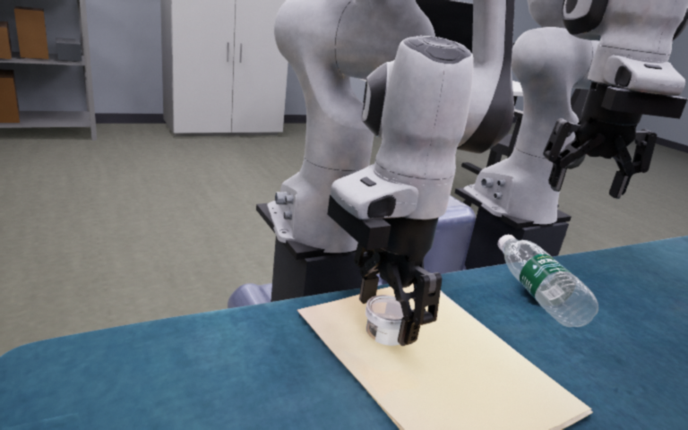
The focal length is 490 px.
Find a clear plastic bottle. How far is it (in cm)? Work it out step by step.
Location: (551, 279)
Edge pixels: (532, 295), (560, 264)
Apparent size = √((560 - 532)² + (295 - 264)²) = 42 px
Actual size ≈ 6.5 cm
Depth = focal length · actual size / apparent size = 490 · 6.5 / 42 = 75.8 cm
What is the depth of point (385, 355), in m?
0.590
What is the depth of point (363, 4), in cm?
66.9
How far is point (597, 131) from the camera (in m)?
0.691
